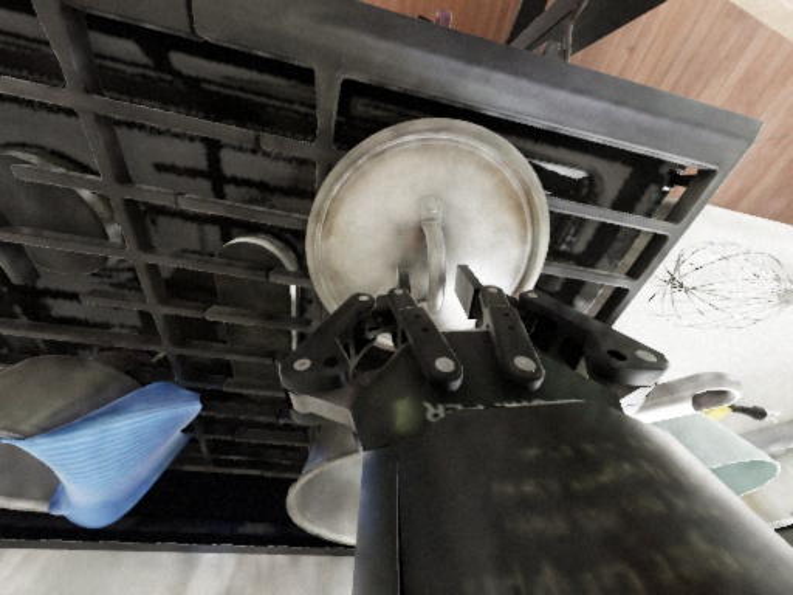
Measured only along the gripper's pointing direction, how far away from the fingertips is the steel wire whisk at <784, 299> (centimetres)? 4.4 centimetres
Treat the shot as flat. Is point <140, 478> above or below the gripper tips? below
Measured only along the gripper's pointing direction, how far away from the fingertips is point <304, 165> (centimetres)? 10.2 centimetres
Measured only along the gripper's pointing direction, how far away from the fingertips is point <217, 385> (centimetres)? 3.9 centimetres
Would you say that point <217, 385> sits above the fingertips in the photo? no
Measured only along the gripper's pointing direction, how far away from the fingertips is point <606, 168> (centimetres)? 7.2 centimetres
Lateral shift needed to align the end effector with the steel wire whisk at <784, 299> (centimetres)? 37.8 centimetres to the right
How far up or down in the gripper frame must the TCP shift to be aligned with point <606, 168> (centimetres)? 6.7 centimetres up
